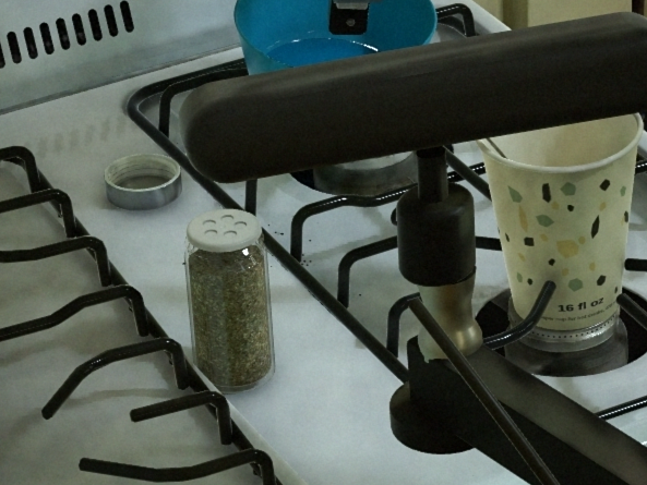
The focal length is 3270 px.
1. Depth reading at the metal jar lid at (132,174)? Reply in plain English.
That's 6.3 ft.
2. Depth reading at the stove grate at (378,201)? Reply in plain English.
That's 6.0 ft.
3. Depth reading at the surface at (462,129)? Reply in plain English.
That's 3.7 ft.
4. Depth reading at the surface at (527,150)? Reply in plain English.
That's 5.8 ft.
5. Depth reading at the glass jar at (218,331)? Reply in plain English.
That's 5.5 ft.
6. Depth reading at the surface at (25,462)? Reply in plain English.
That's 5.4 ft.
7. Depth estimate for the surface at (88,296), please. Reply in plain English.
That's 5.6 ft.
